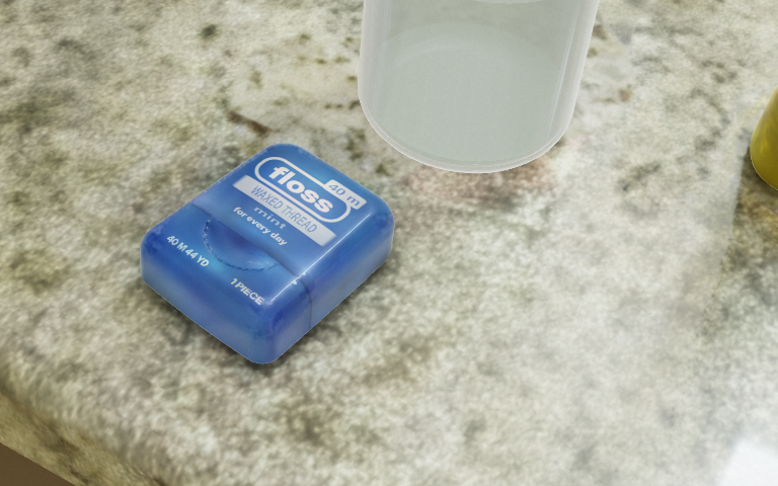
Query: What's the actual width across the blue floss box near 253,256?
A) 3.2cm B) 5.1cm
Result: B
